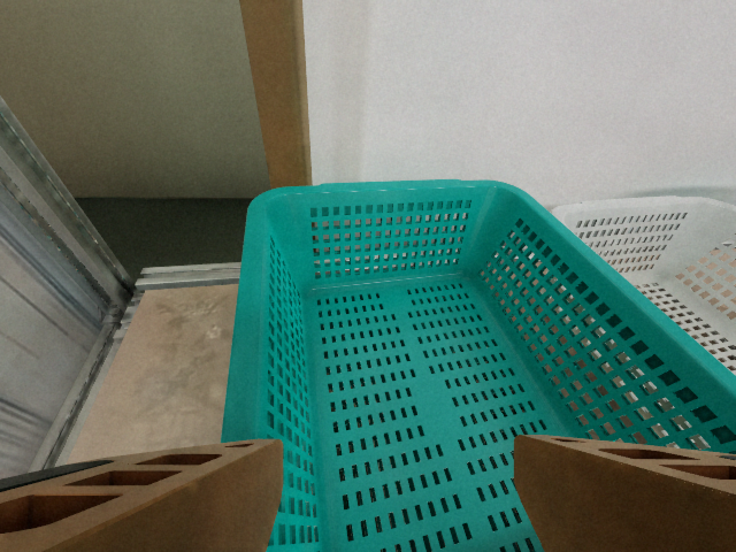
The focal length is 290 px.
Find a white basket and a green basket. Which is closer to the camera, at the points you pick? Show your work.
White basket: at (694, 229), depth ≈ 35.6 cm
Green basket: at (270, 225), depth ≈ 24.0 cm
Comparison: 24.0 < 35.6
Closer: green basket
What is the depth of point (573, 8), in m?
0.291
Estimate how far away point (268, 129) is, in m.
0.324
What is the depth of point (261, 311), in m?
0.166
